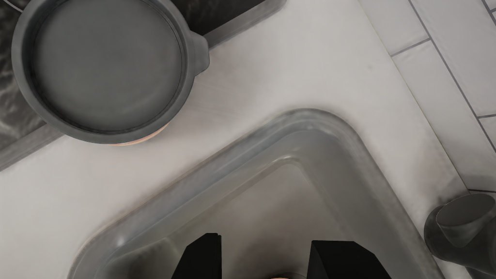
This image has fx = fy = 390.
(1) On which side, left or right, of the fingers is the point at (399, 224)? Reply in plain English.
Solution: From the hand's current position, the point at (399, 224) is to the right.
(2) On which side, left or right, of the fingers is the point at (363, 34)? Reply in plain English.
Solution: From the hand's current position, the point at (363, 34) is to the right.
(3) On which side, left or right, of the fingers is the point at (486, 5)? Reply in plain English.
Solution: From the hand's current position, the point at (486, 5) is to the right.
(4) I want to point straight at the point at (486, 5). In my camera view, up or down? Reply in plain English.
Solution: Per the wrist feed, pointing the jaws at the point at (486, 5) needs a move up.
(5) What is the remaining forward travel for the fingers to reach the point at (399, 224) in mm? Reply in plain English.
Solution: In the pointing direction, the distance still to close between the jaws and the point at (399, 224) is 88 millimetres.
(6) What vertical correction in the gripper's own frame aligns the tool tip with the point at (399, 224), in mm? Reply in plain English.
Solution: In the gripper's frame, the vertical correction needed to align with the point at (399, 224) is 56 millimetres down.
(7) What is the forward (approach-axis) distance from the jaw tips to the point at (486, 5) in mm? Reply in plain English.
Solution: The forward distance from the fingertips along the tool axis to the point at (486, 5) is 83 millimetres.
